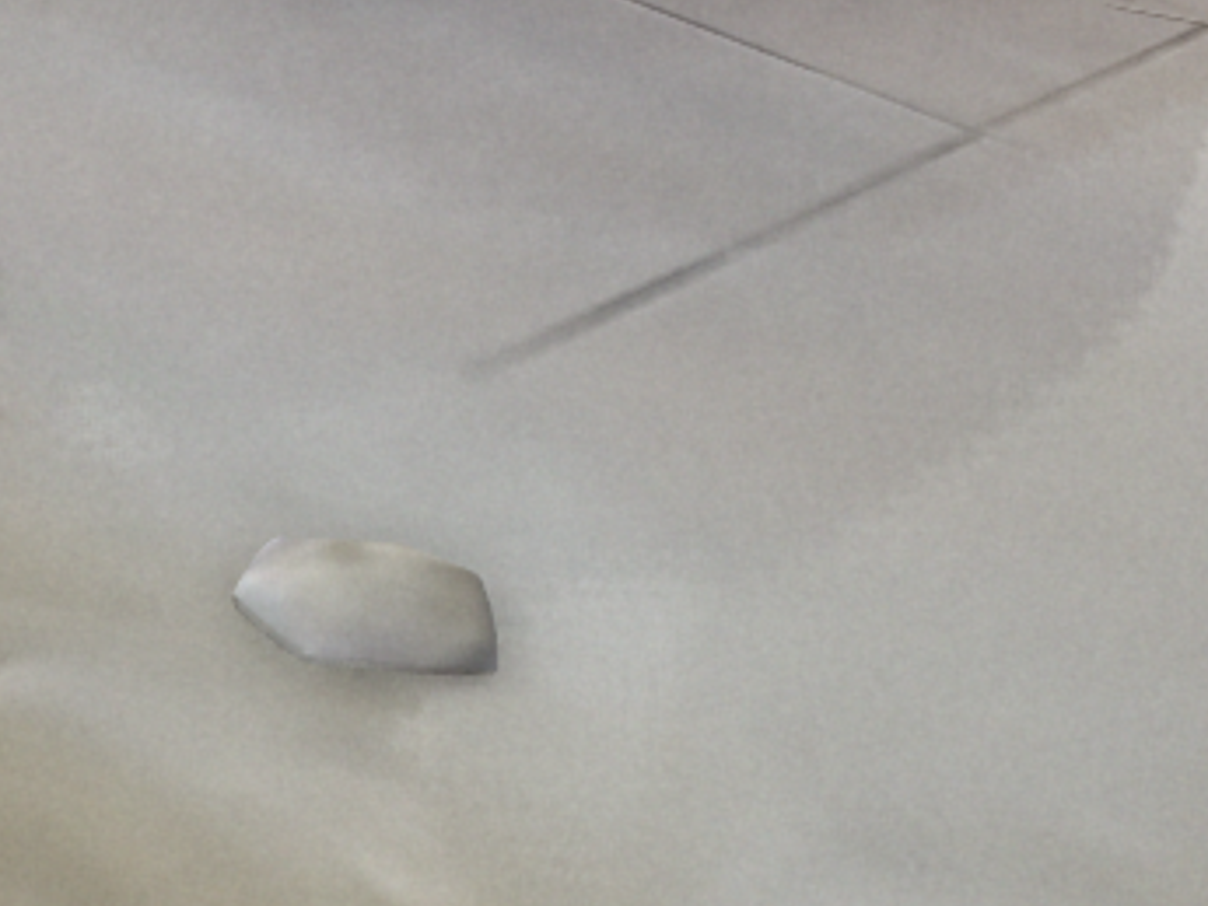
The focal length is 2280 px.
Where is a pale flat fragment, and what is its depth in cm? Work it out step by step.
Position in the image: (439, 613)
Endpoints: (234, 594), (492, 615)
Size in pixels = sqrt((492 - 234)^2 + (615 - 594)^2) = 259 px
Physical size ≈ 3.6 cm
Distance from the camera = focal length * physical size / size in pixels = 2280 * 3.6 / 259 = 31.7 cm
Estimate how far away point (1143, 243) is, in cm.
52.9
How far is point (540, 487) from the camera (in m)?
0.37
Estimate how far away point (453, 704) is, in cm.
30.7
